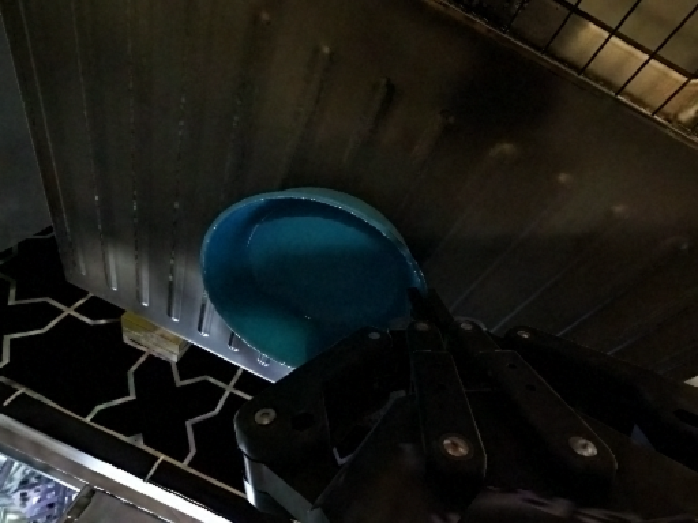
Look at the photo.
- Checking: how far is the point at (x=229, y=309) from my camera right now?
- It's about 19.6cm away.
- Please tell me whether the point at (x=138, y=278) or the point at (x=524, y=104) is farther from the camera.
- The point at (x=138, y=278) is more distant.
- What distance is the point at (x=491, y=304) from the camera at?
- Roughly 19.4cm.
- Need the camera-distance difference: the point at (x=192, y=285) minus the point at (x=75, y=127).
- My estimate is 5.9cm.
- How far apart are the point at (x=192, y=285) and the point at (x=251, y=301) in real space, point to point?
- roughly 7.8cm
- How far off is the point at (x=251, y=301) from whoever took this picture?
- Its depth is about 20.8cm.
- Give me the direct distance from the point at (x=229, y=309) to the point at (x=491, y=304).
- Approximately 14.9cm.
